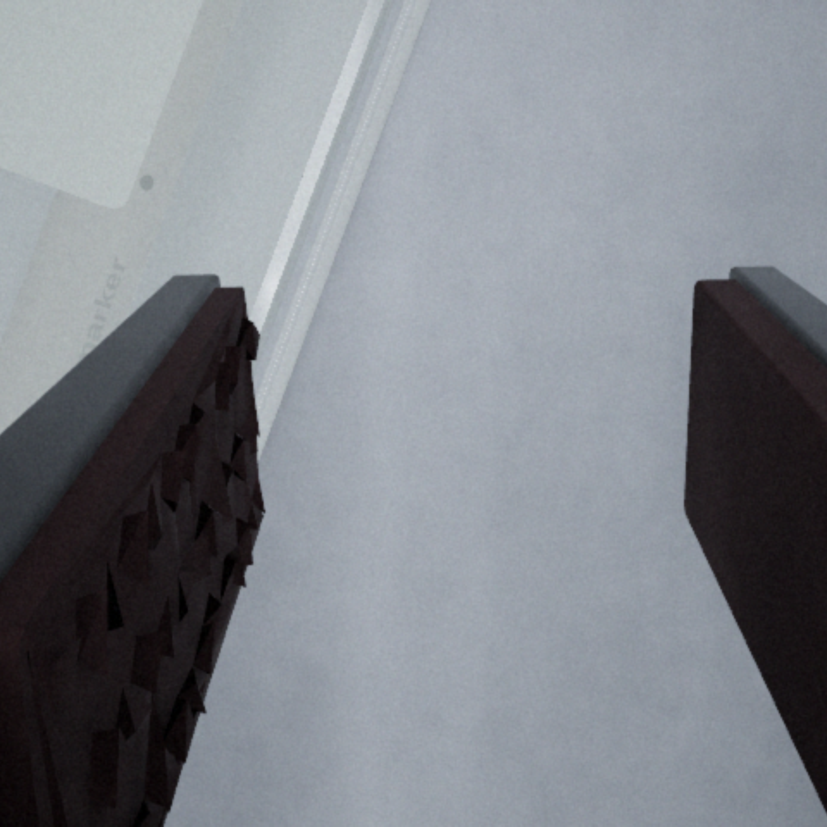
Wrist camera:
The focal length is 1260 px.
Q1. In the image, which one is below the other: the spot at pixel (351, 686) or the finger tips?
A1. the spot at pixel (351, 686)

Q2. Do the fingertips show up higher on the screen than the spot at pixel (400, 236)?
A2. no

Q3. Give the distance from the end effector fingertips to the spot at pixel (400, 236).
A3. approx. 0.065 m

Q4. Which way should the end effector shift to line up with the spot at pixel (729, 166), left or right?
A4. right

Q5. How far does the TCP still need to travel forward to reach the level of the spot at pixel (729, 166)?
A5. approx. 0.068 m

